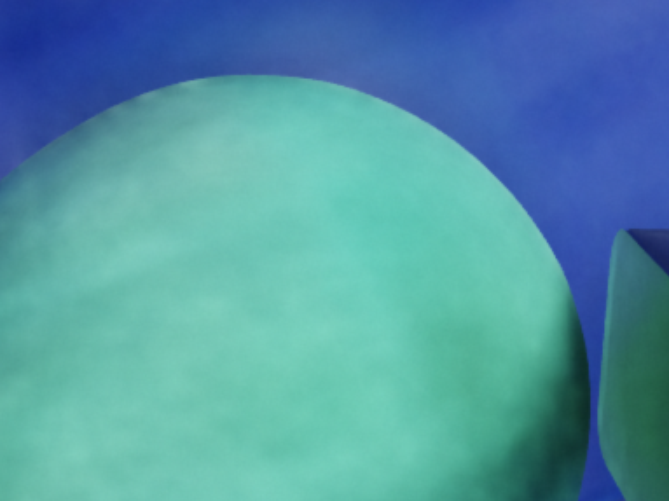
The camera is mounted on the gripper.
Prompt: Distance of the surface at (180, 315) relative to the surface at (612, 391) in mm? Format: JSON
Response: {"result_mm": 42}

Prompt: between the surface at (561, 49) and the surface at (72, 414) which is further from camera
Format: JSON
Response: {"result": "surface at (561, 49)"}

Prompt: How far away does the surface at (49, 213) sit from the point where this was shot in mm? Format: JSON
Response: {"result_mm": 87}

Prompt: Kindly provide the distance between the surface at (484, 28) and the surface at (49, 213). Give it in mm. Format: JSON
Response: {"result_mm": 57}

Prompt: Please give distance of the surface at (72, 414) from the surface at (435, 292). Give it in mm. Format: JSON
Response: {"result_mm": 28}

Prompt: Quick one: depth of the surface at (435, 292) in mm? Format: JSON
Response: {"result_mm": 85}

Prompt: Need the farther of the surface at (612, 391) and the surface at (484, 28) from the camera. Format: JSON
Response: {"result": "surface at (484, 28)"}

